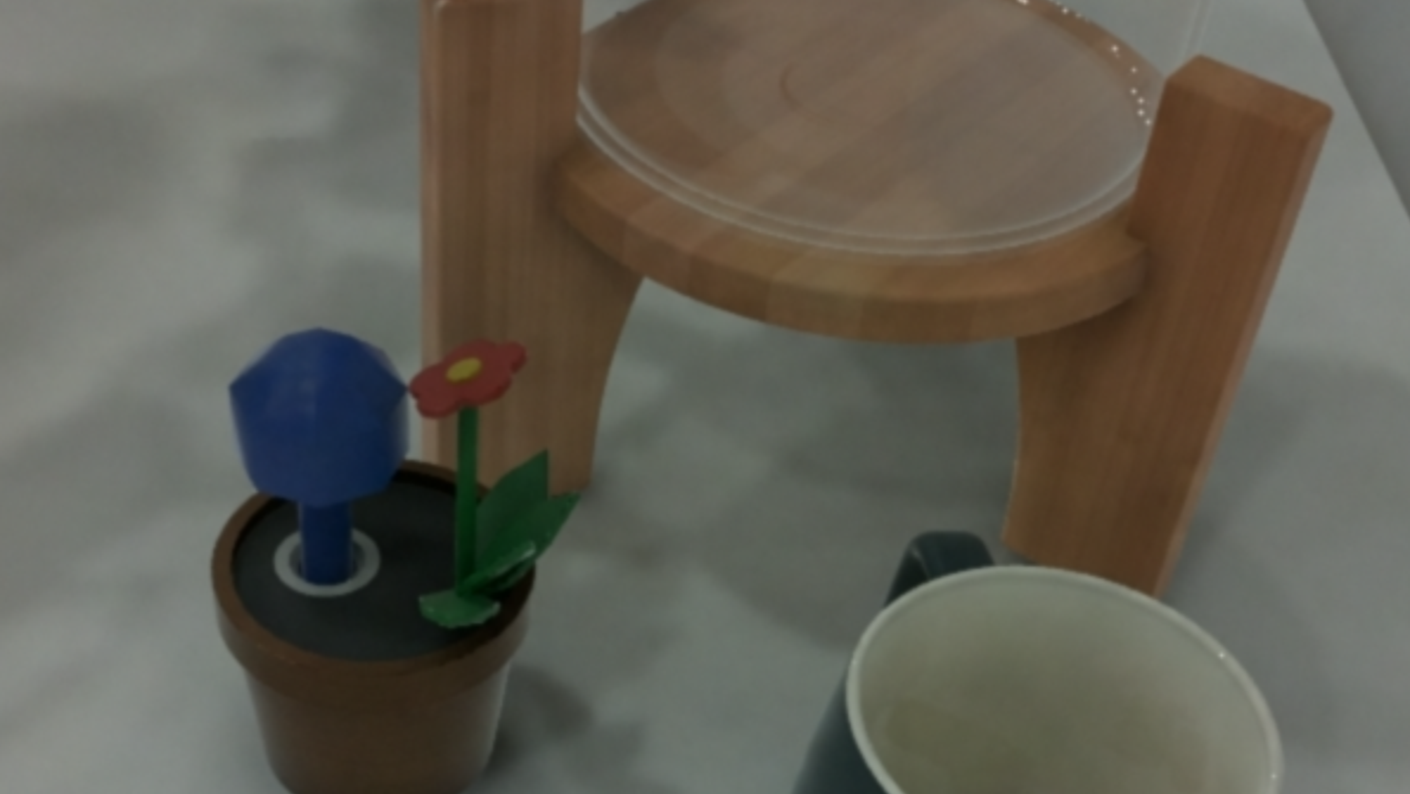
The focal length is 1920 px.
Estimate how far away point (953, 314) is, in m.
0.408
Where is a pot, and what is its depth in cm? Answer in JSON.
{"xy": [380, 669], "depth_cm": 37.9}
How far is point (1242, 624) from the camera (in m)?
0.490
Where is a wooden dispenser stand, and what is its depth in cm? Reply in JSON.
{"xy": [1129, 406], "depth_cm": 45.3}
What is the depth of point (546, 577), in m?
0.481
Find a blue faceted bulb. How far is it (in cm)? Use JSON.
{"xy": [313, 415], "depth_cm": 36.3}
